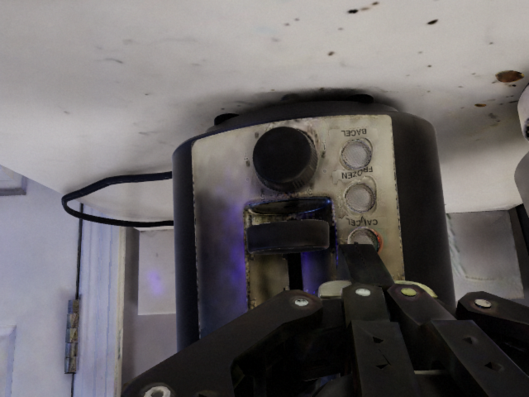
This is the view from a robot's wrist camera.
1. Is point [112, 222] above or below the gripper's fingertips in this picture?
above
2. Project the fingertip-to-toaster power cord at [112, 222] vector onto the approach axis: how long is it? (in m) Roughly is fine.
around 0.29 meters
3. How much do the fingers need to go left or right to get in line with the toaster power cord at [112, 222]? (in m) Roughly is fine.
left: 0.20 meters
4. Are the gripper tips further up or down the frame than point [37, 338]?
up
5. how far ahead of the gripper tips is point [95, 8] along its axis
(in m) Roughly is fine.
around 0.01 meters
